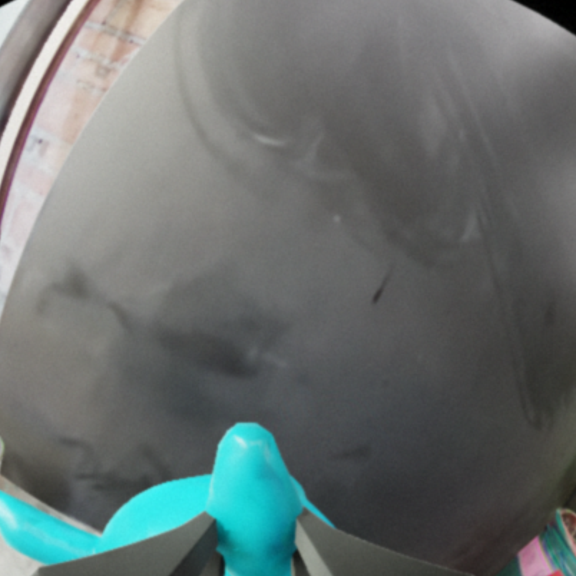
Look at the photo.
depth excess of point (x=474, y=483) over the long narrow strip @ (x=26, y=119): 0.091 m
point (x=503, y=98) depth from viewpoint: 0.343 m
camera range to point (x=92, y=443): 0.298 m
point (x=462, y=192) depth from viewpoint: 0.342 m
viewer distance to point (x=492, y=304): 0.367 m
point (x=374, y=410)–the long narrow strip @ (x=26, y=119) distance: 0.609 m
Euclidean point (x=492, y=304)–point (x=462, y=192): 0.146 m
